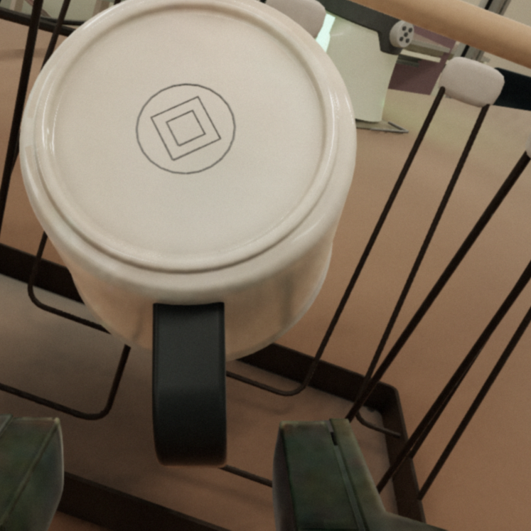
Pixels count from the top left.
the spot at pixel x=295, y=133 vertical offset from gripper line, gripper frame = up 7.3cm
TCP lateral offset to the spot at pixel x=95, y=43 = left 2.1cm
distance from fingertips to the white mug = 7.0cm
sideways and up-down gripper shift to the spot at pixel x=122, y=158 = left 1.2cm; up 6.7cm
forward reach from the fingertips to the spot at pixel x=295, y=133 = 1.7cm
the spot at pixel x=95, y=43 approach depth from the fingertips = 2.8cm
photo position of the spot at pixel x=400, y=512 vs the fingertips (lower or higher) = lower
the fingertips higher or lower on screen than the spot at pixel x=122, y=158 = lower
